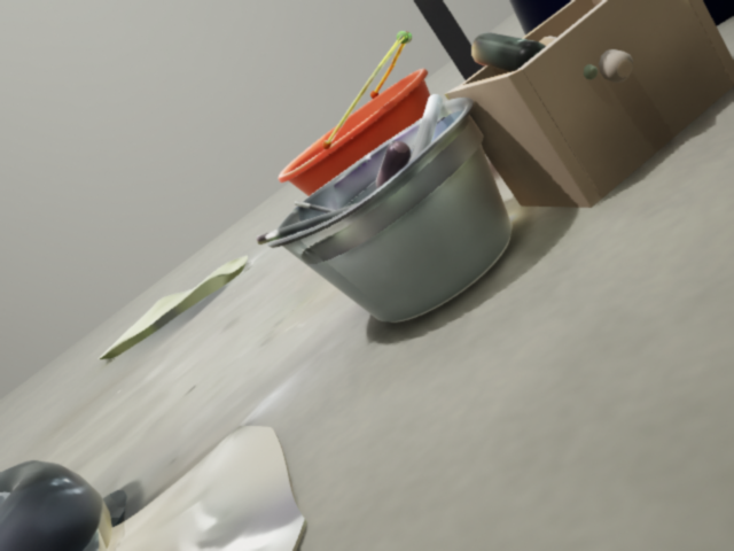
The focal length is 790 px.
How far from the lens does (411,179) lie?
86.6 cm

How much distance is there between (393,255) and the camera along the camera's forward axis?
902 millimetres

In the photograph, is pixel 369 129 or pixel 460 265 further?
pixel 369 129

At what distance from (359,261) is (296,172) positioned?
15.45 inches

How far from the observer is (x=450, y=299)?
945mm

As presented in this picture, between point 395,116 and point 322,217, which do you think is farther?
point 395,116

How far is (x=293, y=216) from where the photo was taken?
1077mm

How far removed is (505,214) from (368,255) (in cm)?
19.4

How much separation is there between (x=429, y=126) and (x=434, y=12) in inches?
30.17

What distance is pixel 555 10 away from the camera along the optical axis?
134.6 centimetres

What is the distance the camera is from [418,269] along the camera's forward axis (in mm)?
914

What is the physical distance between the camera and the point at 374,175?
3.717 feet

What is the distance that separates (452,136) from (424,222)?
103 mm

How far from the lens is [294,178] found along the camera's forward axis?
4.257 feet

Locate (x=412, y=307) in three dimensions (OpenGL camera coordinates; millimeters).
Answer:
(54, -38, -949)

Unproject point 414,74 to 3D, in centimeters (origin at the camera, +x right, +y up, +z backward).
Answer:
(8.3, 35.3, -138.7)

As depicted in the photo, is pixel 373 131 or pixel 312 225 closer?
pixel 312 225

